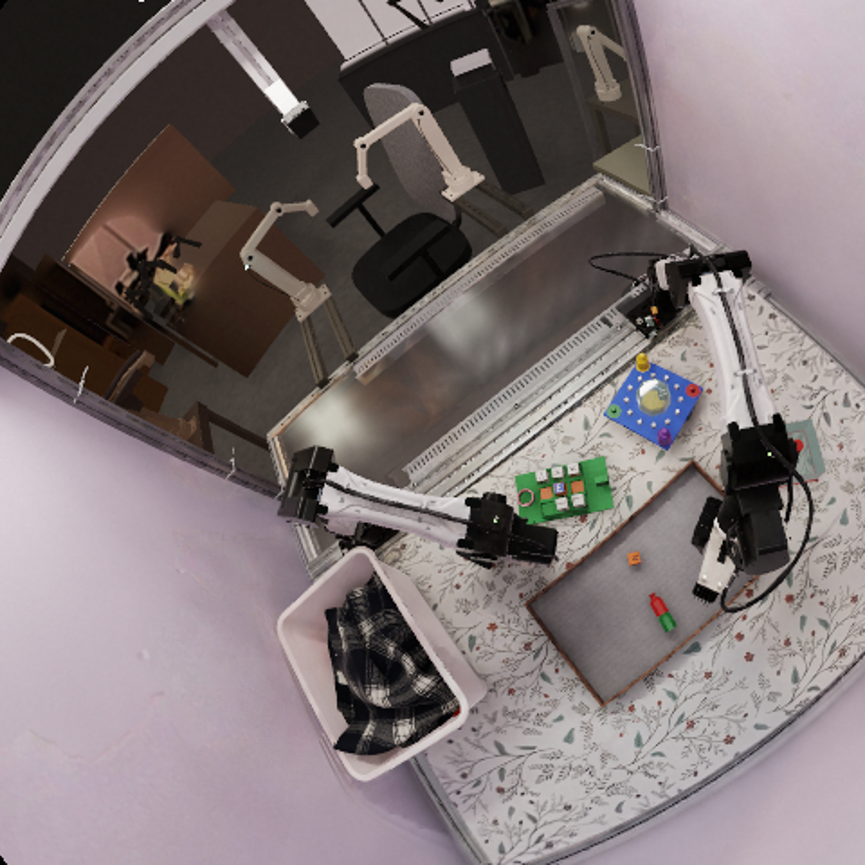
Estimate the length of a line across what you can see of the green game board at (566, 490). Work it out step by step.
True size ~ 17.5 cm
Edge pixels: (517, 500), (608, 482)
Size in the image = sqrt((608 - 517)**2 + (500 - 482)**2) = 93 px
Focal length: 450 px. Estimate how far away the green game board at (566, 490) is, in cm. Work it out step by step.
Distance from the camera = focal length * true size / size in the image = 450 * 17.5 / 93 = 84.7 cm
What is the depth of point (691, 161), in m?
0.77
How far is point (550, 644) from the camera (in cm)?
72.0
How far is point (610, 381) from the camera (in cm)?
89.0
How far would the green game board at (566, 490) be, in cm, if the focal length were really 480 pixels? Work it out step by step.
Distance from the camera = focal length * true size / size in the image = 480 * 17.5 / 93 = 90.3 cm
